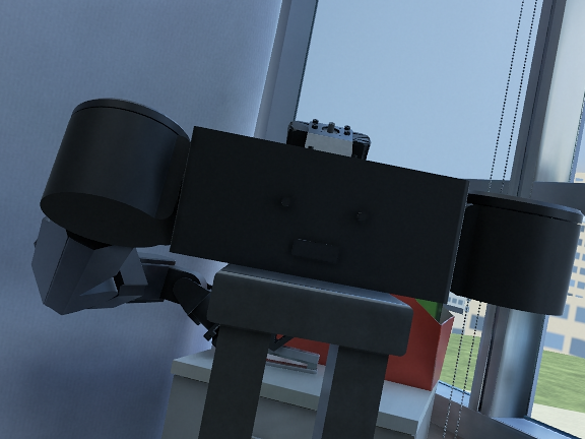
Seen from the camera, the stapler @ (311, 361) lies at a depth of 47.9in.
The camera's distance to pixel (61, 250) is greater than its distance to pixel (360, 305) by 9.7in.
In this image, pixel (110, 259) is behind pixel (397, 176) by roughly 6.5in.
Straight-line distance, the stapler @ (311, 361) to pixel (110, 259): 20.6in.
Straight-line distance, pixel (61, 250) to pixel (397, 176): 15.2in.
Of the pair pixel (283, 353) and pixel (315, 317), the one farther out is pixel (283, 353).
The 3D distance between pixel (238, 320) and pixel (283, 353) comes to 28.0in.
